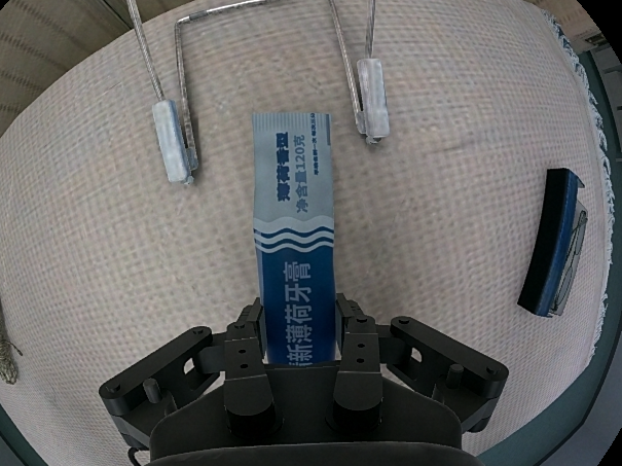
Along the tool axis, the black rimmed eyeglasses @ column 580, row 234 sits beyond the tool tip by 2 in.
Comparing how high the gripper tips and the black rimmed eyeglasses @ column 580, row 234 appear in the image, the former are lower.
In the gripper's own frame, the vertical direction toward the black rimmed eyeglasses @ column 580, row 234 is up.
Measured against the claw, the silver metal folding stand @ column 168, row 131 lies left.
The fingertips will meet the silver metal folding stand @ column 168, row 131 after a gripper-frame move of 3 in to the left, 5 in up and 1 in forward.
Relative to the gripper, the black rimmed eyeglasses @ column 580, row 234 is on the right.
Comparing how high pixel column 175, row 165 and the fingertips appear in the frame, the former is higher.
